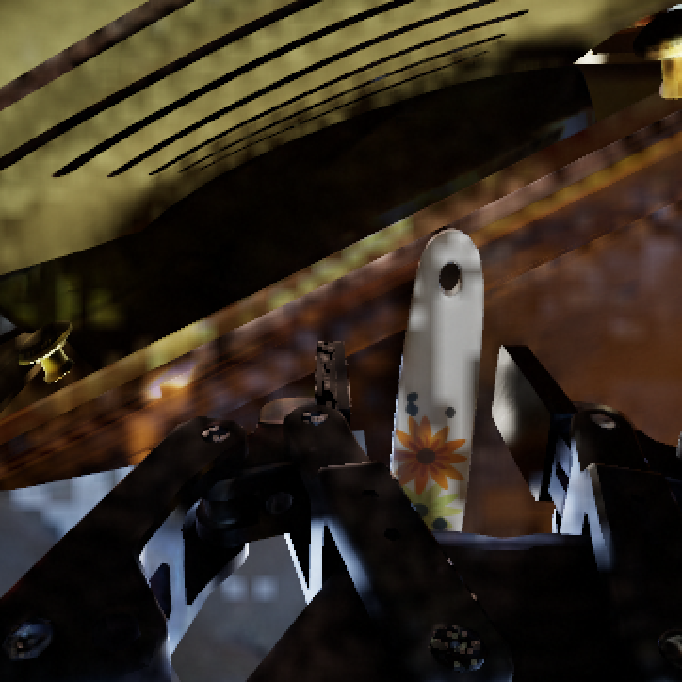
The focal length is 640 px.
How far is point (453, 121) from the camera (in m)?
0.457
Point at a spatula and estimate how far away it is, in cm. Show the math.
Location: (419, 443)
Opposite edges: (399, 374), (478, 382)
Apparent size = √((478 - 399)² + (382 - 374)²) = 79 px
True size ≈ 2.1 cm
Depth = focal length × true size / apparent size = 640 × 2.1 / 79 = 17.0 cm
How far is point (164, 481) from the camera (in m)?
0.103
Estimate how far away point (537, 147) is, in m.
0.462
